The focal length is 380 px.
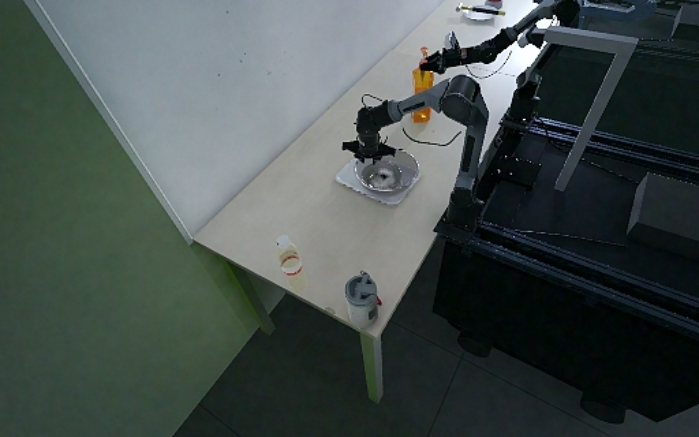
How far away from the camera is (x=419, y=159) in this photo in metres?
1.407

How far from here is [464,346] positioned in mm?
1641

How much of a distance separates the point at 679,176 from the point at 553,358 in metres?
0.726

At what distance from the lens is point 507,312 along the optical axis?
4.125 ft

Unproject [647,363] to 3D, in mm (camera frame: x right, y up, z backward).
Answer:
(838, -409, -1064)

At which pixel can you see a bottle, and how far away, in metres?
(299,279), 1.029 metres

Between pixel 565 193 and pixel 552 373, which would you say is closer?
pixel 565 193

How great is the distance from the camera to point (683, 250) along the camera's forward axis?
1039 millimetres

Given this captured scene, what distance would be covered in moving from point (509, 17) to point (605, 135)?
1.119 metres

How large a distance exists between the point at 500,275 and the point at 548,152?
54.1cm

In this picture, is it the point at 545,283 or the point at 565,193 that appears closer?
the point at 545,283

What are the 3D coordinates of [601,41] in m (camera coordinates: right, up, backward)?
(0.605, 0.425, -0.910)

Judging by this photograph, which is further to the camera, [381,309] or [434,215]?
[434,215]

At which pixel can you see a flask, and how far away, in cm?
(366,297), 90.7 cm

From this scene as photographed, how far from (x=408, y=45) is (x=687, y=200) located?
141.6cm

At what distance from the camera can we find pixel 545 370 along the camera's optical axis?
151.7cm

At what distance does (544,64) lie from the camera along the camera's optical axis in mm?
1275

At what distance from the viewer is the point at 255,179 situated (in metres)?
1.405

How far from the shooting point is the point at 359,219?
4.072 feet
